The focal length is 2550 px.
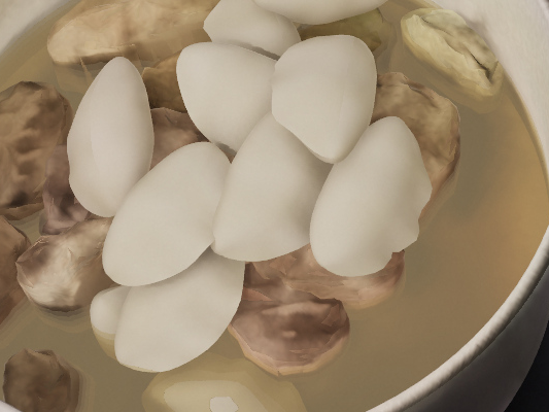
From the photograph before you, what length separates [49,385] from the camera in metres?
0.666

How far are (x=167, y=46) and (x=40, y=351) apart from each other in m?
0.102

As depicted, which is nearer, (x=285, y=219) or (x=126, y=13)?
(x=285, y=219)

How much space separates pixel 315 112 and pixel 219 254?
0.045 m

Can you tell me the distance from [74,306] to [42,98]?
6.6 cm

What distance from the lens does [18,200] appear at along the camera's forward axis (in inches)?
27.60

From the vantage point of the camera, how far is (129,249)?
2.190 feet

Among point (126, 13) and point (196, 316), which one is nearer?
point (196, 316)

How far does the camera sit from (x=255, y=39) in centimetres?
70.3

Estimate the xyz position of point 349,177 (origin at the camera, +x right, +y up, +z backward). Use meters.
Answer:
(0.020, 0.007, -0.664)

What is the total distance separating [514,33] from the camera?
2.261 feet

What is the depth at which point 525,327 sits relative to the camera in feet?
2.156

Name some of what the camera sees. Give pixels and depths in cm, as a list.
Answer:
- dumplings (337, 87): 67.3 cm
- off-white oval food (116, 160): 67.6 cm

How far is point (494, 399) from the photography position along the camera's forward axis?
2.192 feet

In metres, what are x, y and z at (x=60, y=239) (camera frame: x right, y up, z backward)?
(-0.057, -0.009, -0.678)

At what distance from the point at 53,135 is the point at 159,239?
0.192ft

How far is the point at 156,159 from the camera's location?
691 mm
